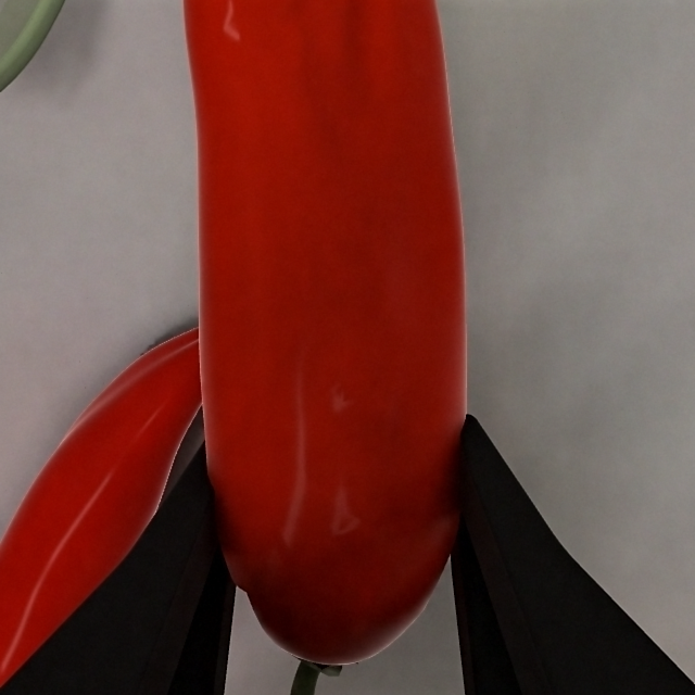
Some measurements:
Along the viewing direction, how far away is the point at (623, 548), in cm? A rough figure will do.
19 cm
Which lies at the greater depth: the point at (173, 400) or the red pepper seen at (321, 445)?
the point at (173, 400)
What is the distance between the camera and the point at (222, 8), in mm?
92 mm
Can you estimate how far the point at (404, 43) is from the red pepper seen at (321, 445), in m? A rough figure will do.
0.06 m
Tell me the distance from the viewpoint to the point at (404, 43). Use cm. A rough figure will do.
10 cm
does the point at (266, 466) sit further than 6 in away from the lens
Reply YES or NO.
NO
